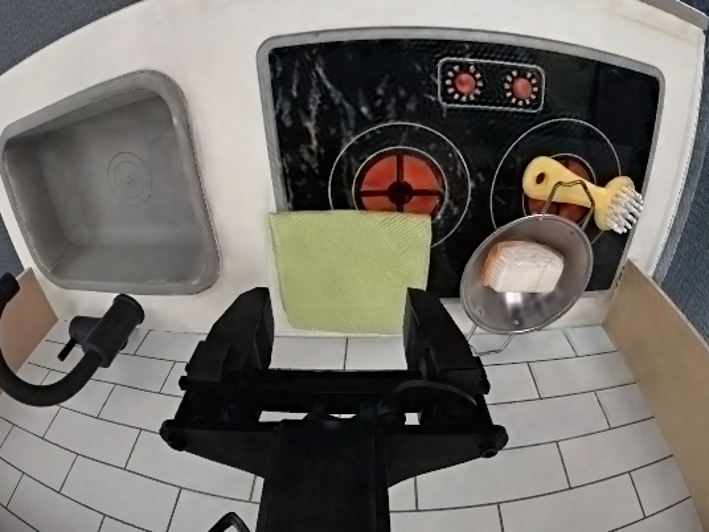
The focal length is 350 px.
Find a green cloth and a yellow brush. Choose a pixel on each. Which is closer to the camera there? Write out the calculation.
Green cloth: pixel (355, 261), depth: about 24.4 cm
Yellow brush: pixel (613, 211), depth: about 18.9 cm
Compare the depths: 18.9 < 24.4
Answer: yellow brush
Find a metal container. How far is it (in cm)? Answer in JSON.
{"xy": [484, 303], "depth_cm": 24.6}
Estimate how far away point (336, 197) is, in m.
0.224
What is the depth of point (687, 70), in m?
0.150
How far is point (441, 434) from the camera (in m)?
0.081
